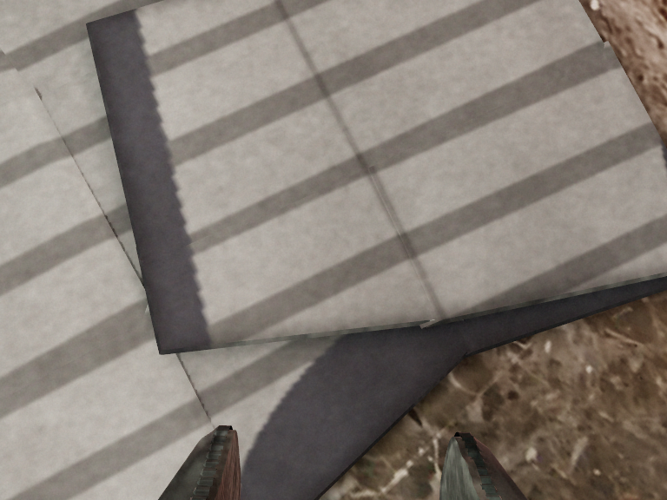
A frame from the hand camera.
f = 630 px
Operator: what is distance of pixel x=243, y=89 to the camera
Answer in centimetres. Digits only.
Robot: 17.7
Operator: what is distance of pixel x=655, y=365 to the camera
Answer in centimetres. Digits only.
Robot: 18.2
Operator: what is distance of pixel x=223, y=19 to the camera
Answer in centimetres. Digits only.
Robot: 18.0
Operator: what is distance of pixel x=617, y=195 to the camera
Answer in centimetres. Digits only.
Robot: 18.0
